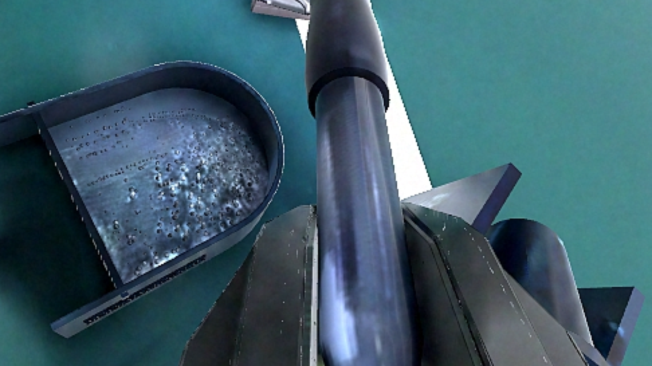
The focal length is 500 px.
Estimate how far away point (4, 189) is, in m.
0.197
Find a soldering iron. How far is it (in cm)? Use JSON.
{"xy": [369, 326], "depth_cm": 7.0}
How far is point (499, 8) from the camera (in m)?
0.344
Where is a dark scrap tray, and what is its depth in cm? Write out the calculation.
Pixel: (153, 183)
Edges: (98, 83), (186, 271)
Size in the image = √((186 - 98)² + (271 - 83)²) = 208 px
Real size ≈ 8.1 cm
Distance = focal length · real size / size in the image = 500 · 8.1 / 208 = 19.5 cm
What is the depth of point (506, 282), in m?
0.063
